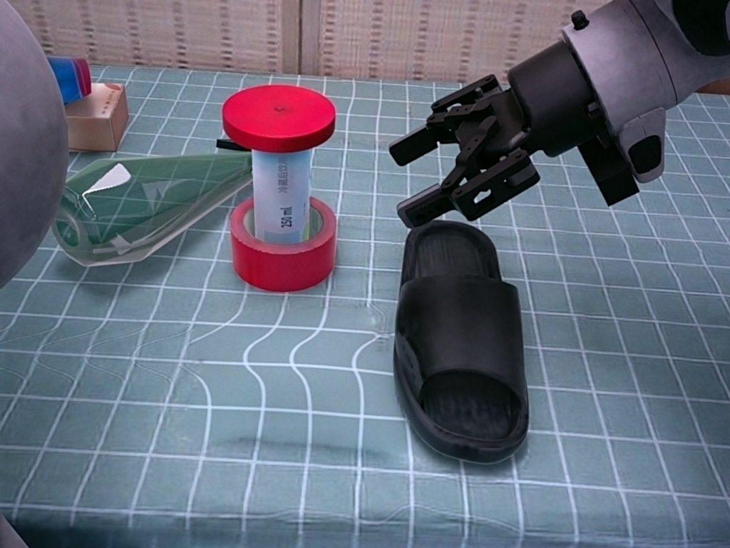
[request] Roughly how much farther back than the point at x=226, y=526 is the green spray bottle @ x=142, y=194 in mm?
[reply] 151
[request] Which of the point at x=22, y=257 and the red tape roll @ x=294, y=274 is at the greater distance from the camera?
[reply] red tape roll @ x=294, y=274
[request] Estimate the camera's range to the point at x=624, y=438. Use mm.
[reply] 586
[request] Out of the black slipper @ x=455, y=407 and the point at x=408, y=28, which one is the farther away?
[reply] point at x=408, y=28
